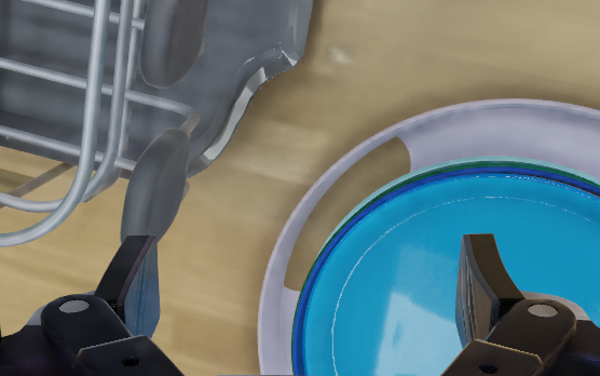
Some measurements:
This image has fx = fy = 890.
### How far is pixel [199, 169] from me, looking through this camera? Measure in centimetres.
39.8

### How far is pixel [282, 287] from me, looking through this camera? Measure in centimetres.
44.3

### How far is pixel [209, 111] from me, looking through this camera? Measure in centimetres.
40.3

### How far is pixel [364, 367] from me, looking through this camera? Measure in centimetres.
40.7

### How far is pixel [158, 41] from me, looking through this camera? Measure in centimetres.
27.4

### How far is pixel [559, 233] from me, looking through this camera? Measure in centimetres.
36.1

